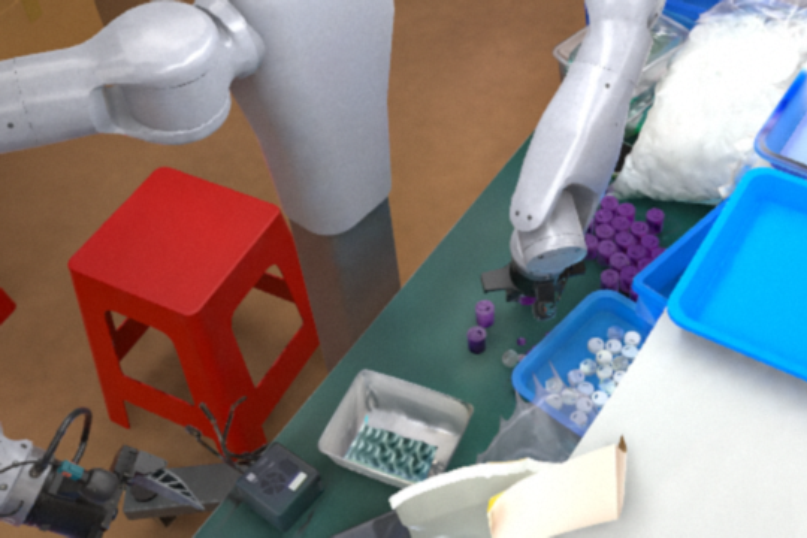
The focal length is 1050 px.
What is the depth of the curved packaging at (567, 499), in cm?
84.7
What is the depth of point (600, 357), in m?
1.477
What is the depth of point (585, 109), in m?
1.222
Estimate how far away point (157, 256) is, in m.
1.966
